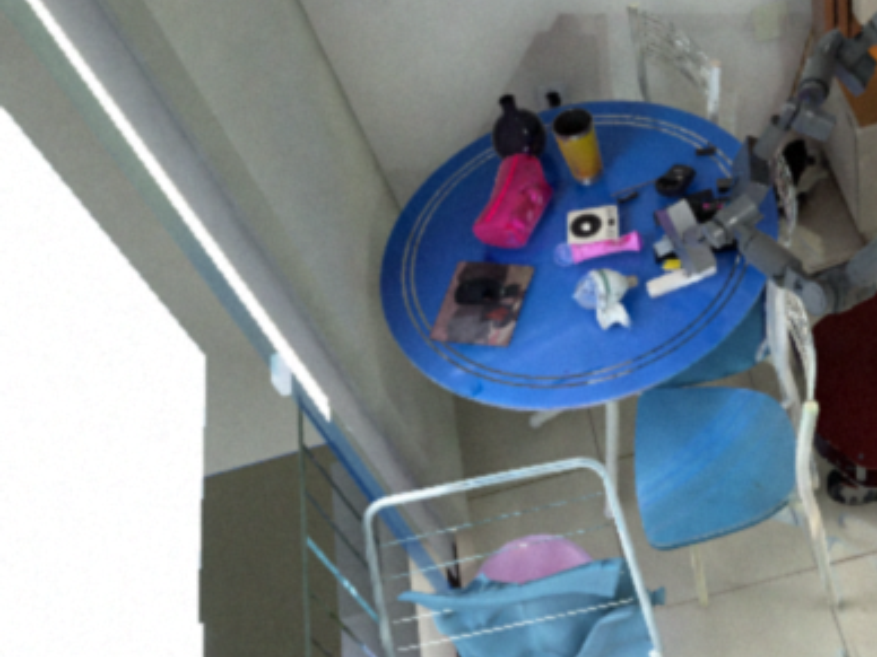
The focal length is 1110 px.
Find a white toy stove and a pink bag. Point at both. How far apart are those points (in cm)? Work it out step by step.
White toy stove: at (582, 220), depth: about 244.0 cm
Pink bag: at (514, 229), depth: about 242.2 cm
Gap across the image: about 15.0 cm
Depth gap = 244.0 - 242.2 = 1.8 cm
Distance = sqrt(gap across the image^2 + depth gap^2) = sqrt(15.0^2 + 1.8^2) = 15.1 cm
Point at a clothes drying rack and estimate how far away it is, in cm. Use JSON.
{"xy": [371, 509], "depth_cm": 199.4}
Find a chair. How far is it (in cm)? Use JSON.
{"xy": [690, 459], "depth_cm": 241.1}
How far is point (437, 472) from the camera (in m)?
2.758
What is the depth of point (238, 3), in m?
2.139
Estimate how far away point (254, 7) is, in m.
2.246
